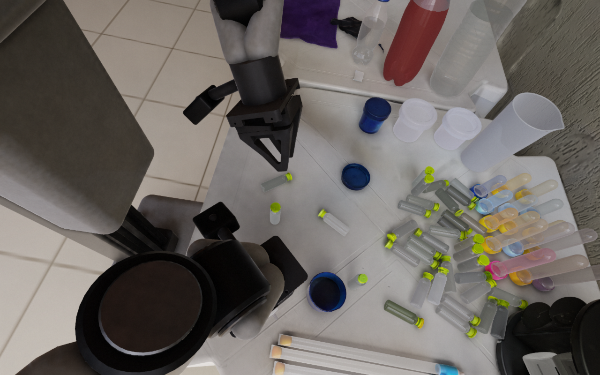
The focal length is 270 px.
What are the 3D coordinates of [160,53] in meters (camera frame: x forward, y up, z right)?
(1.693, 0.828, -0.863)

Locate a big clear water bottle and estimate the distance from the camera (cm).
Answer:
[463, 58], 63.1 cm

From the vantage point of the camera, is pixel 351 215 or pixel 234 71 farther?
pixel 351 215

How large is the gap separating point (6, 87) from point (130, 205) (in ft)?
0.765

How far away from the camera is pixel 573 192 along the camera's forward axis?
648 millimetres

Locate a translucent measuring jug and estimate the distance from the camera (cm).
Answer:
(499, 138), 53.1 cm

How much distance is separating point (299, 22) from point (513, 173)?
71.0 centimetres

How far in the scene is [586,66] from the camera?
0.662 meters

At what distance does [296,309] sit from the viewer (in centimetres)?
45.3

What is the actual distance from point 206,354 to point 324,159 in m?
0.414

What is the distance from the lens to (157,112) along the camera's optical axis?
1.473 metres

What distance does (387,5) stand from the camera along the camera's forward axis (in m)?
0.936

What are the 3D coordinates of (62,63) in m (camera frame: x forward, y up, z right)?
(0.274, 0.123, -0.237)

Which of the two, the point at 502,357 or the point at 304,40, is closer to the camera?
the point at 502,357

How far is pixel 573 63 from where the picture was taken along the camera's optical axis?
69.7cm

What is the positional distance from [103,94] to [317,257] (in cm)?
39.8

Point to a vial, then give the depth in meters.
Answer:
[404,313], 0.450 meters

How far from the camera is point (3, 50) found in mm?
220

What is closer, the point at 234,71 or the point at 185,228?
the point at 234,71

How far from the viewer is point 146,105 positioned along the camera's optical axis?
1.486 metres
